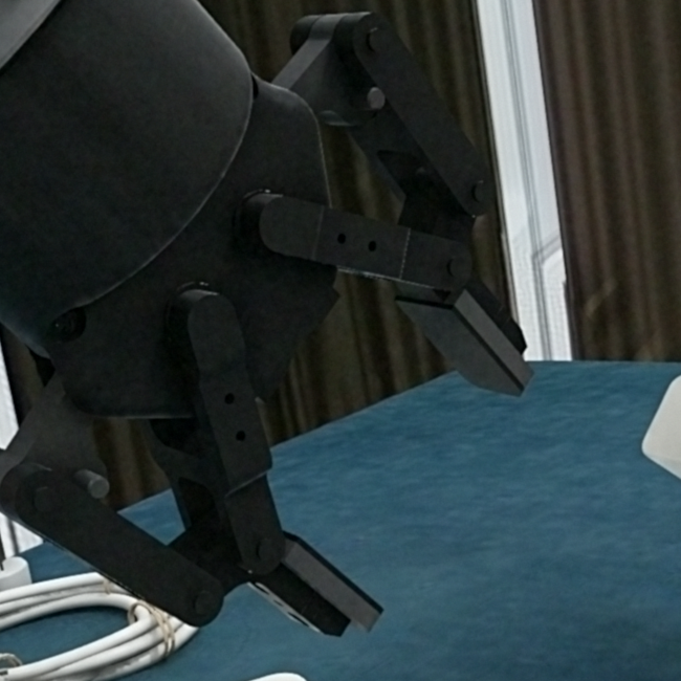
Q: Please compare the point at [461, 67] and the point at [587, 565] and say which is nearer to the camera.
A: point at [587, 565]
Q: How far from the camera would you say the point at [367, 665] is (inches)? No need to be exact. Digits only.
A: 25
Q: Find the depth of the point at [605, 79]. Report lengths in inches. No need to be exact. Digits only.
A: 58
Q: Which of the point at [655, 666] and the point at [589, 570] is at the greater distance from the camera?
A: point at [589, 570]
Q: Tell me the distance between the camera and the point at [389, 441]. Report lengths in inches. No need to be exact. Digits only.
A: 40
Q: If you stretched a string from the point at [461, 67] straight to the point at [367, 665], how long would it be (inches)? No need to be exact. Digits only.
A: 34
